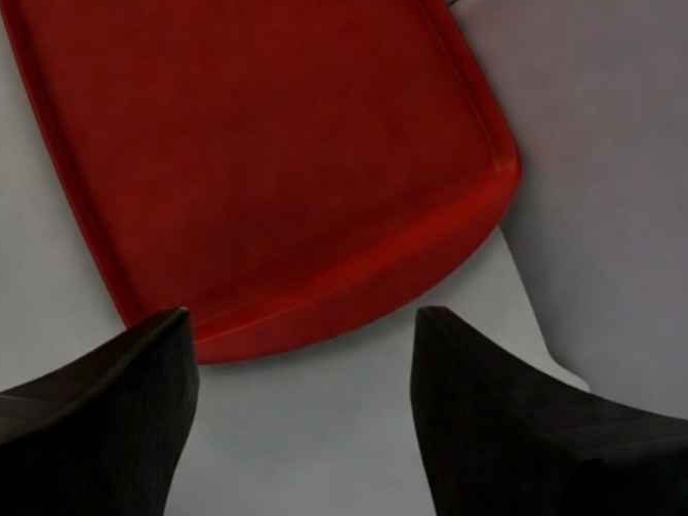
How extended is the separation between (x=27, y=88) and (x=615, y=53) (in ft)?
0.981

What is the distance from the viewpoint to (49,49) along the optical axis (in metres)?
0.224

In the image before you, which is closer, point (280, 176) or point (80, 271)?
point (80, 271)

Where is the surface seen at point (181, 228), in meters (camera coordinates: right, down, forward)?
(-0.081, -0.015, 0.244)

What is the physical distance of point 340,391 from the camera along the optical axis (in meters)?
0.271

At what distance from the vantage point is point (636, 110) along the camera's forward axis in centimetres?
23.1

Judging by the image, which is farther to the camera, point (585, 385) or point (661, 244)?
point (585, 385)

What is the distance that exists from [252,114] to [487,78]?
15.8 centimetres

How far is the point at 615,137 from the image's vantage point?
25.0cm

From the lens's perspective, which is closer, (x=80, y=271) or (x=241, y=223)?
(x=80, y=271)

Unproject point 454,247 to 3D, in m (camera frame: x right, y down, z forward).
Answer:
(0.060, -0.006, 0.272)

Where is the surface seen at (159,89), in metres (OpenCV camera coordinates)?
(-0.096, -0.090, 0.246)

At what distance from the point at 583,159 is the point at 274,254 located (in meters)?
0.189

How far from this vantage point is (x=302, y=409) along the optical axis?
262 millimetres

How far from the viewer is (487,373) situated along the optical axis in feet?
0.228

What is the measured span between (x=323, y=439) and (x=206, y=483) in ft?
0.223

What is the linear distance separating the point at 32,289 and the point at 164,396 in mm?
177

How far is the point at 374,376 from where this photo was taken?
0.917 feet

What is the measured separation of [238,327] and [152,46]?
15.9 cm

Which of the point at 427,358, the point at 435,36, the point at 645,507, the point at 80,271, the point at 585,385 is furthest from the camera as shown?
the point at 585,385

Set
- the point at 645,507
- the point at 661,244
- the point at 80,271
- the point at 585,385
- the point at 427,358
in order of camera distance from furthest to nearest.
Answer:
the point at 585,385, the point at 661,244, the point at 80,271, the point at 427,358, the point at 645,507

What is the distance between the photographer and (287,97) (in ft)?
0.893

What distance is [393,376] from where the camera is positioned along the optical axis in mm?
284
